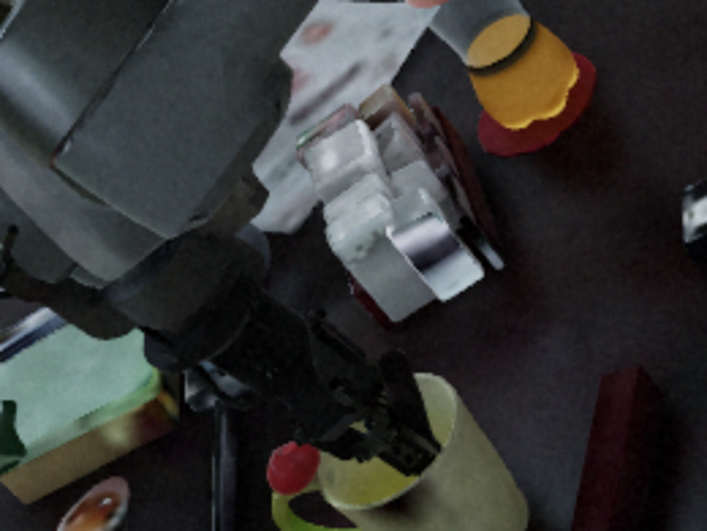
Seen from the camera, the yellow cup at column 485, row 510 lies at a depth of 1.79 m.
The distance from the camera to pixel column 221, row 510 is 1.97 m.
When pixel column 414, row 325 and pixel column 1, row 50 are compared by camera distance, the farther is pixel column 414, row 325.
